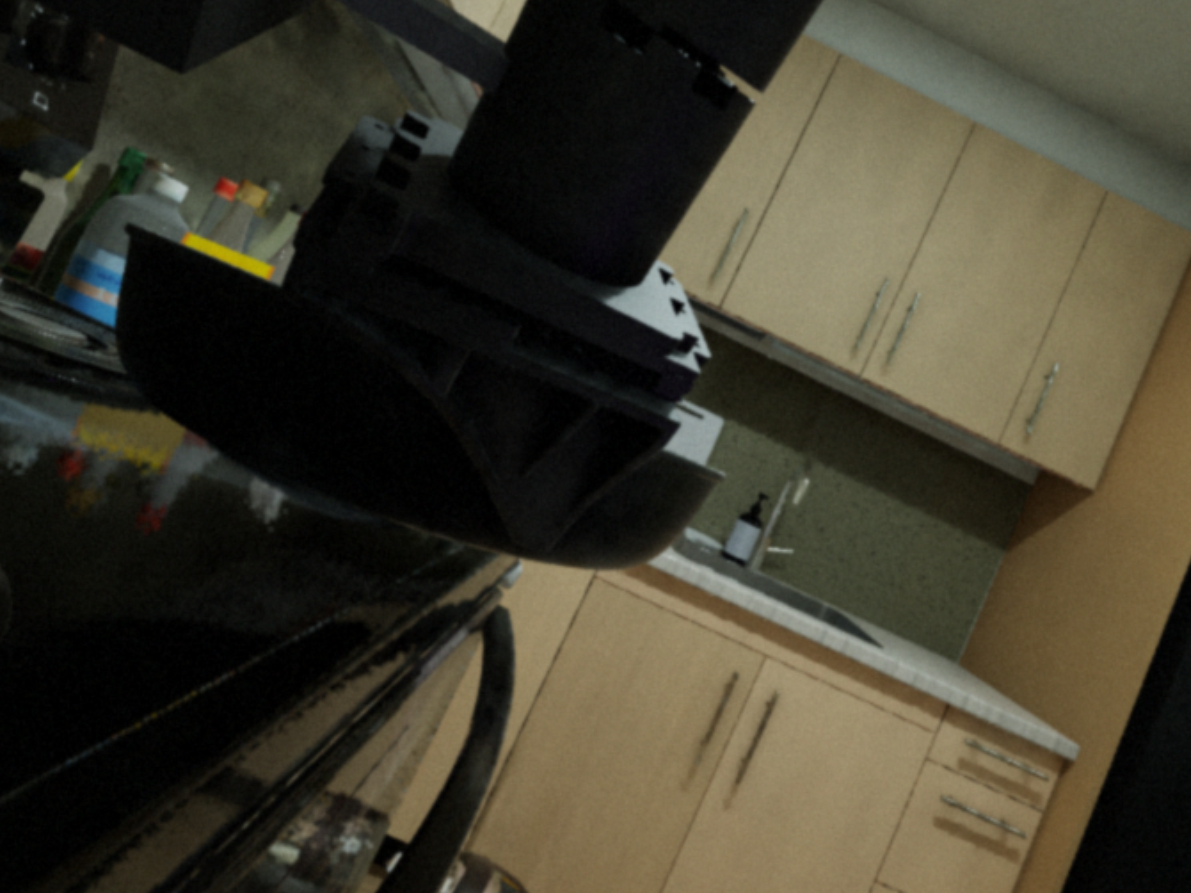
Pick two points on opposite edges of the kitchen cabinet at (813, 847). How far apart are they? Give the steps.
True size ≈ 41.0 cm
Opposite edges: (702, 799), (876, 875)
Size in pixels = √((876 - 702)² + (875 - 799)²) = 190 px
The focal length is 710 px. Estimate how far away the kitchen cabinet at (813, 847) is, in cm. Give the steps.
Distance = focal length · true size / size in pixels = 710 · 41.0 / 190 = 153.2 cm
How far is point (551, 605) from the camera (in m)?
1.501
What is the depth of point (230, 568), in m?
0.311
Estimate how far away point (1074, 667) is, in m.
1.678
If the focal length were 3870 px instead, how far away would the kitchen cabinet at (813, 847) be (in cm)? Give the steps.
Distance = focal length · true size / size in pixels = 3870 · 41.0 / 190 = 835.1 cm
